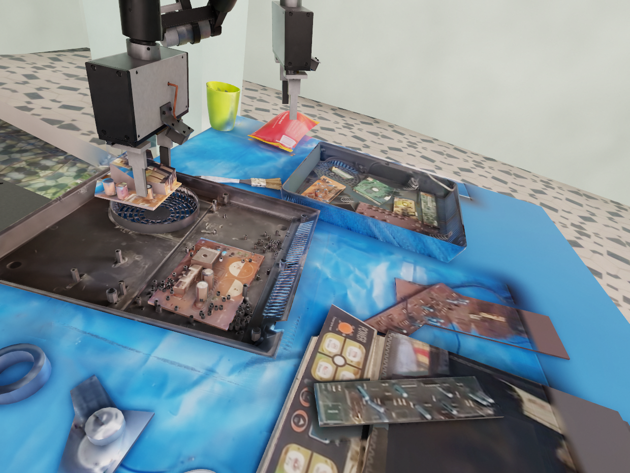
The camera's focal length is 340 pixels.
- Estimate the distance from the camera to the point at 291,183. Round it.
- 26 inches.
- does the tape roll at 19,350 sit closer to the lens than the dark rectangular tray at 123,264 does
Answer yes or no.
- Yes.
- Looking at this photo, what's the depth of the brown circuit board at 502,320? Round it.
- 20 inches.
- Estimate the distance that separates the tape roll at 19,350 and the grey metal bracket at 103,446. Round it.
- 5 inches.
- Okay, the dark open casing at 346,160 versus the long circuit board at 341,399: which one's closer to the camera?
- The long circuit board.
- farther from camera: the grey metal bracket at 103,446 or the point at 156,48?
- The point at 156,48.
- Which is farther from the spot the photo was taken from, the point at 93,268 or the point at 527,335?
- The point at 527,335.
